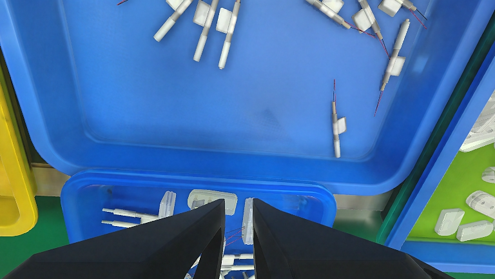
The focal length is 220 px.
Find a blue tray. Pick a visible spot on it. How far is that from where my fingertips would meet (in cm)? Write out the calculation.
Where the fingertips would meet: at (239, 211), depth: about 10.5 cm
Blue tray: at (102, 102), depth: about 18.8 cm
Ahead = object depth - fingertip depth = 18.8 - 10.5 = 8.3 cm
Right of the fingertips: about -12.2 cm
Down from the fingertips: about -6.7 cm
Total distance = sqrt(ahead^2 + right^2 + down^2) = sqrt(8.3^2 + (-12.2)^2 + (-6.7)^2) = 16.2 cm
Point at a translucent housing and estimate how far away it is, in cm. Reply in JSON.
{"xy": [481, 199], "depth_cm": 22.6}
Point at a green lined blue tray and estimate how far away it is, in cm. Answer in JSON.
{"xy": [438, 253], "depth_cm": 24.6}
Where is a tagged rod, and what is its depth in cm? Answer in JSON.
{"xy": [338, 126], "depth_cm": 20.7}
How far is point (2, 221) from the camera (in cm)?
20.6
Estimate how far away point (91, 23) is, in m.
0.163
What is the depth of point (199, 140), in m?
0.209
